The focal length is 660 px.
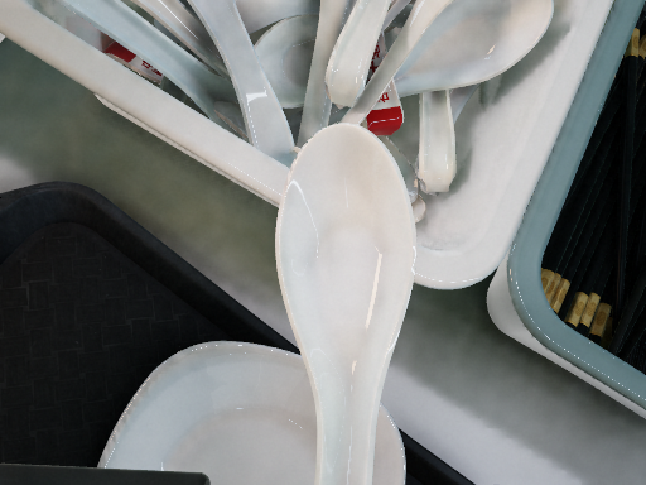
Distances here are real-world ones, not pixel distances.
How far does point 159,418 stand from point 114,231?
0.086m

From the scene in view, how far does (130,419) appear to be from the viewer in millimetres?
262

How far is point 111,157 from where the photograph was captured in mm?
322

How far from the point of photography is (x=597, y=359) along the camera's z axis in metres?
0.259

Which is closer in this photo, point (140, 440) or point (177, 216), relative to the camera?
point (140, 440)

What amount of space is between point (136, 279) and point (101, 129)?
78 mm

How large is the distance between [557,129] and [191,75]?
0.164 m

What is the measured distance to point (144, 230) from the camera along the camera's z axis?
11.69 inches

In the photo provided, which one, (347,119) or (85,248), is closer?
(347,119)

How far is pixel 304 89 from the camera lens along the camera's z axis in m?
0.313

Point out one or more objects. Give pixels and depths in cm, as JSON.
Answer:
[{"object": "grey blue bin", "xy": [533, 329], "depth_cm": 25.5}, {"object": "black chopstick", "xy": [622, 202], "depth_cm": 37.8}, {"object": "white spoon", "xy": [338, 268], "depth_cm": 19.4}]

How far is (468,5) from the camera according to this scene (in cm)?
30.5

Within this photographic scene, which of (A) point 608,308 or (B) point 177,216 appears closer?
(B) point 177,216

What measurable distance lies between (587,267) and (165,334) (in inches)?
9.19

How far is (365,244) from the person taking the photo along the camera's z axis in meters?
0.195

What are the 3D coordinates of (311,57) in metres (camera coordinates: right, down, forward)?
(-0.006, -0.089, 0.318)

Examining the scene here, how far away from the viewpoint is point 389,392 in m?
0.331

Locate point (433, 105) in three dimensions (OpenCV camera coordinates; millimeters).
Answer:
(53, -65, 315)
